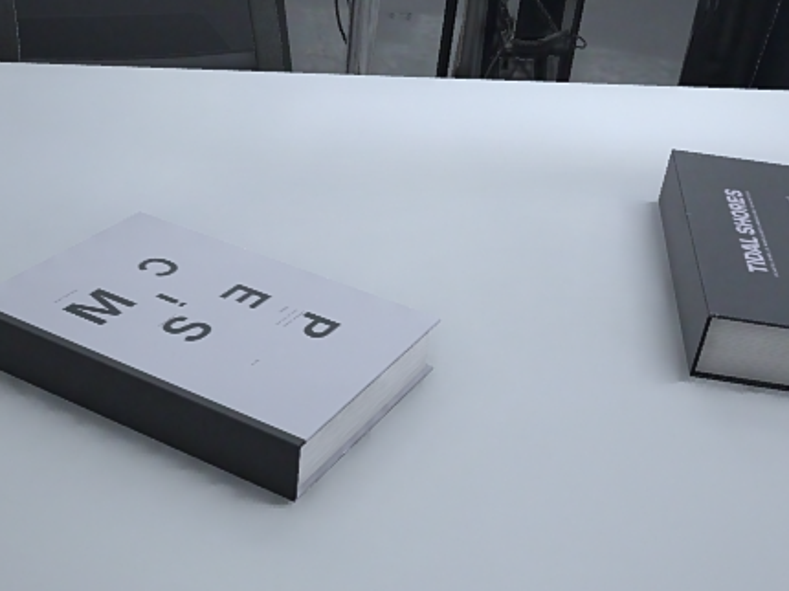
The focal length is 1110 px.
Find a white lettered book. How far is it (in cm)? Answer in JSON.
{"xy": [169, 347], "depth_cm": 58.1}
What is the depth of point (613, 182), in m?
0.909
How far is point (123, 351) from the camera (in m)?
0.574
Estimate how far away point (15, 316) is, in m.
0.593
